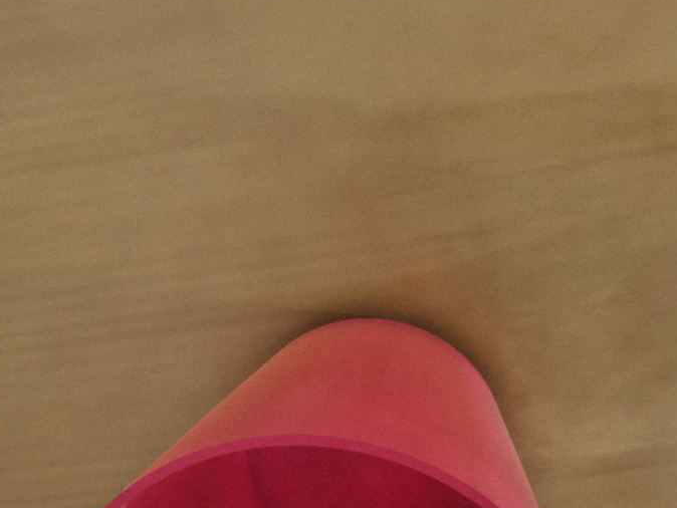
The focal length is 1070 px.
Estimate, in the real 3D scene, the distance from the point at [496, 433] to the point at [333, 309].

56 millimetres

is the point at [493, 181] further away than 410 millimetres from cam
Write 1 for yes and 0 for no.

0

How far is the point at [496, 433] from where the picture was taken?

179 millimetres

